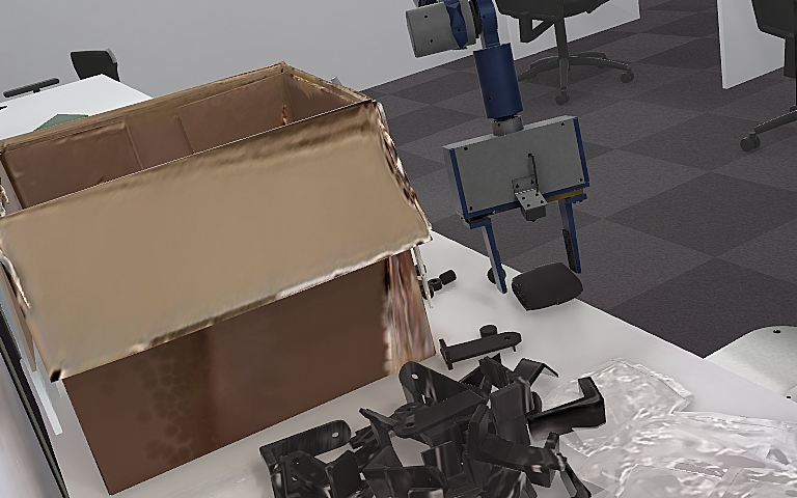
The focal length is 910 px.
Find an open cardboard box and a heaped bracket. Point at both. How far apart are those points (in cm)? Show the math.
Open cardboard box: at (195, 316), depth ≈ 81.1 cm
Heaped bracket: at (342, 472), depth ≈ 80.3 cm
Difference across the image ≈ 19.1 cm
Depth difference = 81.1 − 80.3 = 0.8 cm
Total distance = √(difference across the image² + depth difference²) = √(19.1² + 0.8²) = 19.1 cm
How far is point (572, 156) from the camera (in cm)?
104.4
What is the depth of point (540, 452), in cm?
76.7
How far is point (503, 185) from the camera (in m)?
1.038
